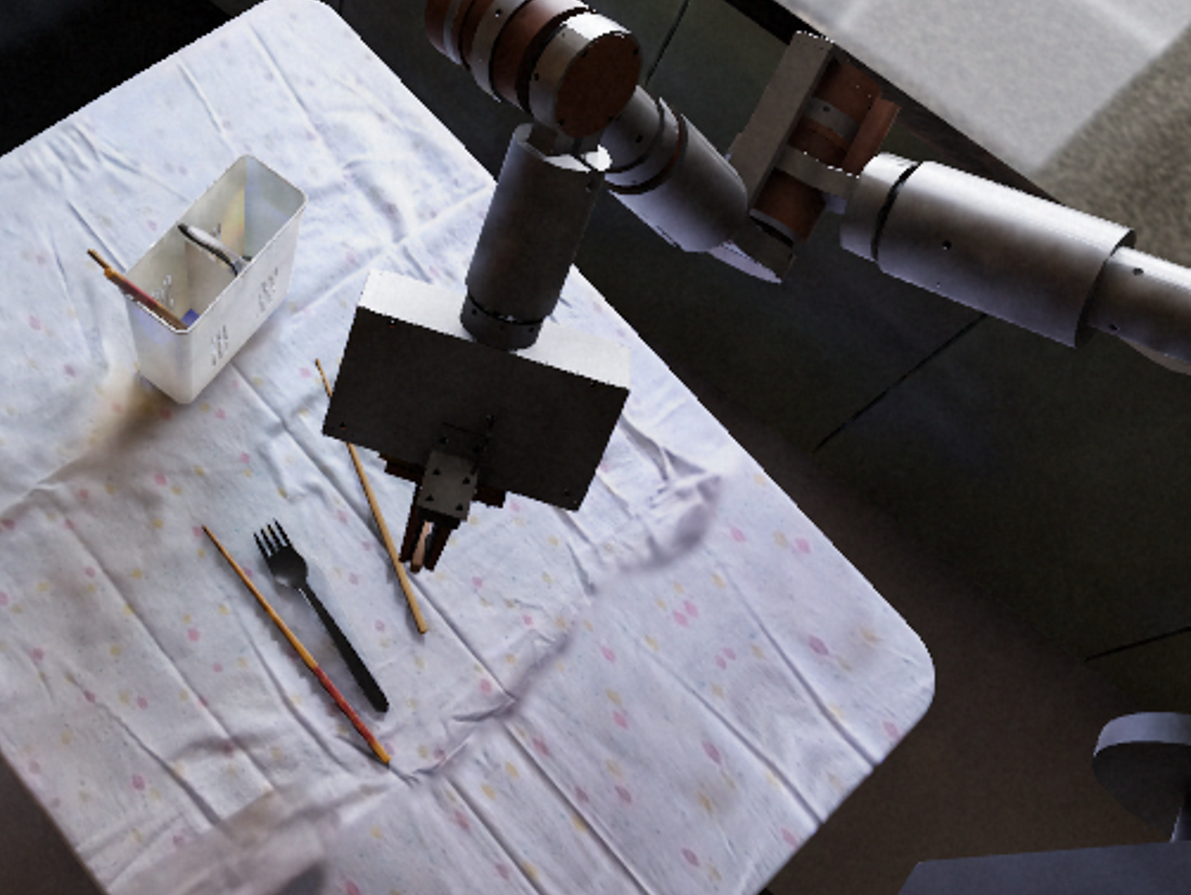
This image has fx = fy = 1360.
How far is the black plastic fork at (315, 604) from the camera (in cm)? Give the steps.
Real span ~ 17.1 cm
Opposite edges: (261, 529), (388, 707)
Apparent span = sqrt((388 - 261)**2 + (707 - 529)**2) = 219 px
Distance = focal length * real span / apparent span = 1360 * 17.1 / 219 = 106.2 cm
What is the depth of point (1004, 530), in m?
1.691
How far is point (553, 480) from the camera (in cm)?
71.6
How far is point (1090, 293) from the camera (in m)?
0.754
